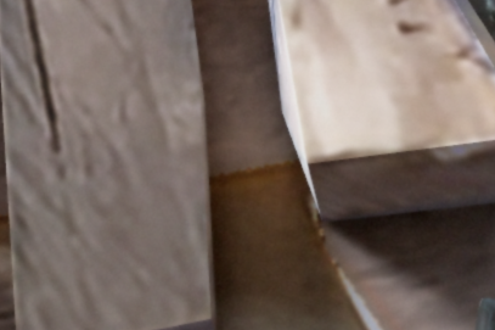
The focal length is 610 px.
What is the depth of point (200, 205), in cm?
16.4
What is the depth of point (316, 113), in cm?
16.3
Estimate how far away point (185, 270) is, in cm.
15.6
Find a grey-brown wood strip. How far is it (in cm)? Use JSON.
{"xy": [89, 136], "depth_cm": 17.0}
